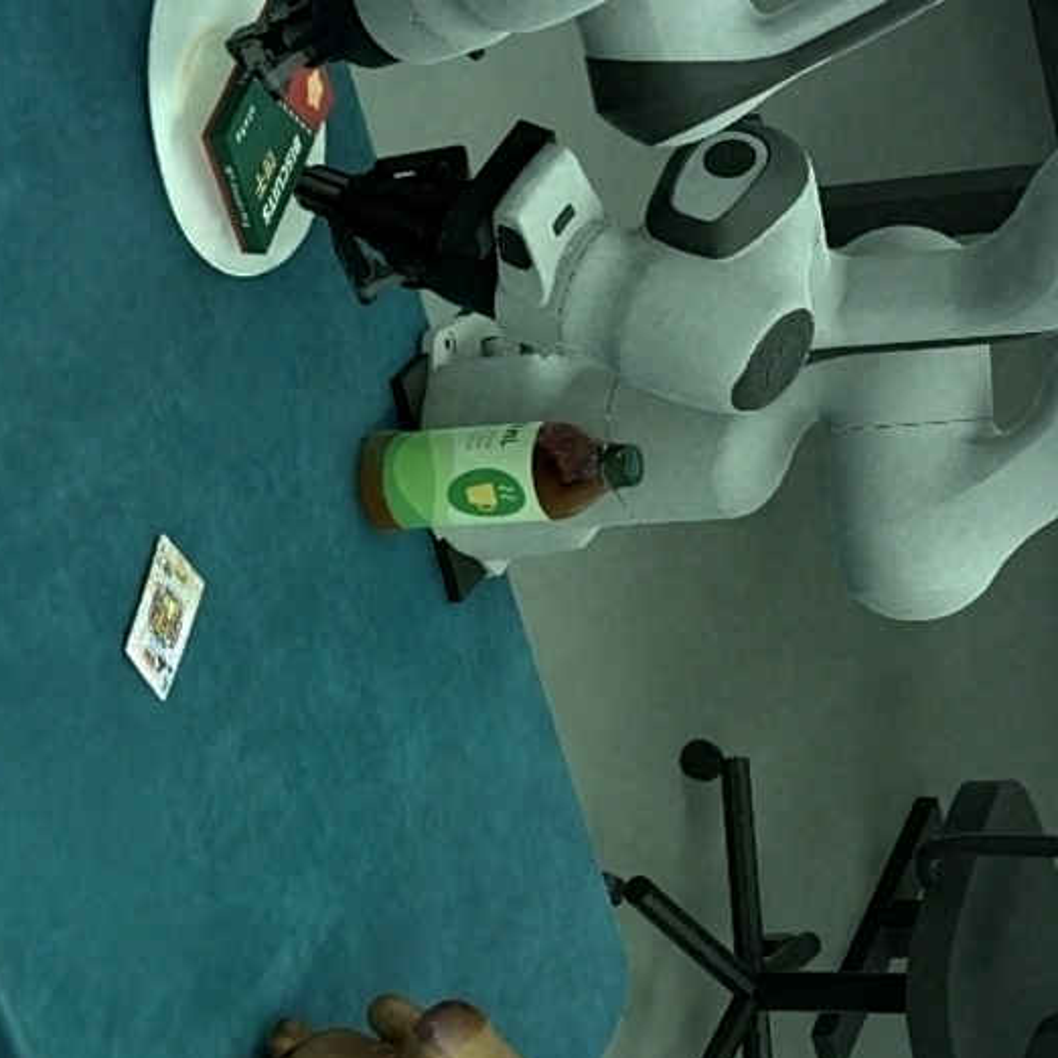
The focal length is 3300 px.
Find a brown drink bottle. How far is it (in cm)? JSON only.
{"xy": [503, 461], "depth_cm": 215.2}
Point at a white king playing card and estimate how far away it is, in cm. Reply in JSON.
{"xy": [175, 594], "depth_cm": 199.4}
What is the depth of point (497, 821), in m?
2.375
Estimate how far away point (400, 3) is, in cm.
181.9
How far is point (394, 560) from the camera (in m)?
2.251
